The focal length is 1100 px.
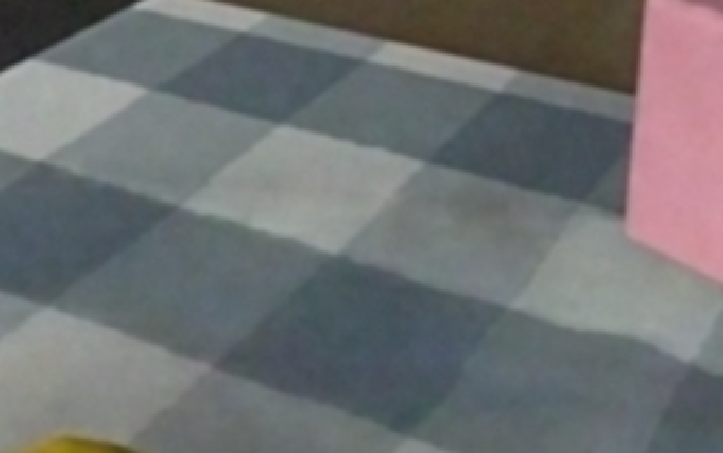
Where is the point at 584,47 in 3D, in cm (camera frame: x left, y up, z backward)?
(-8.3, 6.7, -41.1)

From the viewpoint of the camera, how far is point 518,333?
10.82 inches

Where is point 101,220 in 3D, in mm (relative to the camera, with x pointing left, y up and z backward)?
(74, 1, -332)

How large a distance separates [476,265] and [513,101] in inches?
3.77

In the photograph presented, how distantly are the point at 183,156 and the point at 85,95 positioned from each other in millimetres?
59

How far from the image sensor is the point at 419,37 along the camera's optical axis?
0.425m

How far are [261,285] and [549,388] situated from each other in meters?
0.086

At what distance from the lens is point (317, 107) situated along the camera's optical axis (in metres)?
0.382

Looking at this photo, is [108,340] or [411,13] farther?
[411,13]

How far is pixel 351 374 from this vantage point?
26.7cm

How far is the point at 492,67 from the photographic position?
1.311 feet

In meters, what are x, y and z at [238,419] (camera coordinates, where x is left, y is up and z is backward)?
(0.028, -0.044, -0.257)

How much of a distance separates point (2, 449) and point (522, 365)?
0.119 meters

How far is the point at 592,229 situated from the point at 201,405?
0.121 metres

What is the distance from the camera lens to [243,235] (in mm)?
320

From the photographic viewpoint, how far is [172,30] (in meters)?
0.440

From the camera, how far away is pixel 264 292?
11.70 inches

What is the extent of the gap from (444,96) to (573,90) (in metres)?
0.045

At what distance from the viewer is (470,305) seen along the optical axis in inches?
11.25
